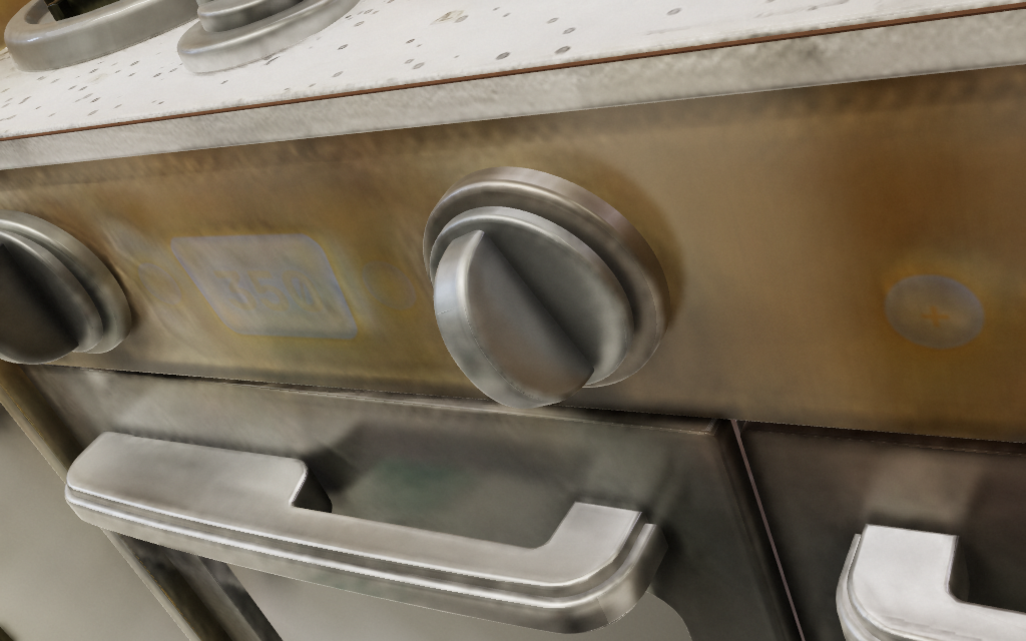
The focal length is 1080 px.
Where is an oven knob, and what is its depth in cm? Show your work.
Pixel: (492, 270)
Endpoints: (475, 208), (575, 393)
Size in pixels = sqrt((575 - 475)**2 + (393 - 208)**2) = 210 px
True size ~ 4.6 cm
Distance from the camera = focal length * true size / size in pixels = 1080 * 4.6 / 210 = 23.7 cm
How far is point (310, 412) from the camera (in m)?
0.341
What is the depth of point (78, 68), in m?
0.347
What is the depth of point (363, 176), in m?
0.259
